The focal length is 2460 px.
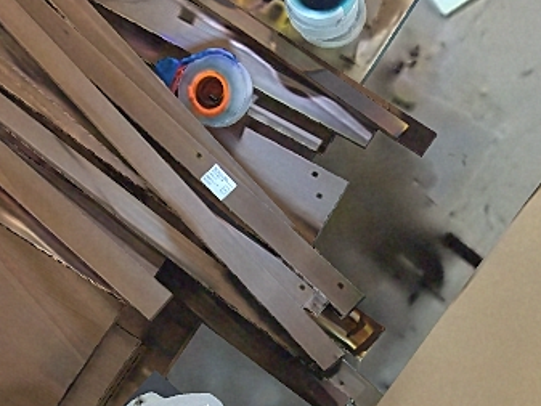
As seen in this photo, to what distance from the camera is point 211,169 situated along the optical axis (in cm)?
456.6

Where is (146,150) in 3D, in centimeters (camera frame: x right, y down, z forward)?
(-23.0, -9.9, 457.0)

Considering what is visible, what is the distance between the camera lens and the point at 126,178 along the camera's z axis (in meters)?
4.618

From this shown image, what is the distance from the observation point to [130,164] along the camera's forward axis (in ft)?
15.014

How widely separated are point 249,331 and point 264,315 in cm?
6.1

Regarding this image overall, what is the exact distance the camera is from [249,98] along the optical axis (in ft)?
15.310

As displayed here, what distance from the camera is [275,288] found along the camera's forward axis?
445.4 cm

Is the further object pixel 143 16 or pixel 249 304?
pixel 143 16

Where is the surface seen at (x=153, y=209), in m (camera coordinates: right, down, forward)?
(-0.219, 0.012, 4.594)

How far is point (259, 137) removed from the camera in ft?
15.402

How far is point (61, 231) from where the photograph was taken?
4.551 m

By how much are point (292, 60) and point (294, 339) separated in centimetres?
57.4

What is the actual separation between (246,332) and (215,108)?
0.449 m

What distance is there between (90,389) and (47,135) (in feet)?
1.602

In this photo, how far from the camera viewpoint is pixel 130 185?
461.3 centimetres
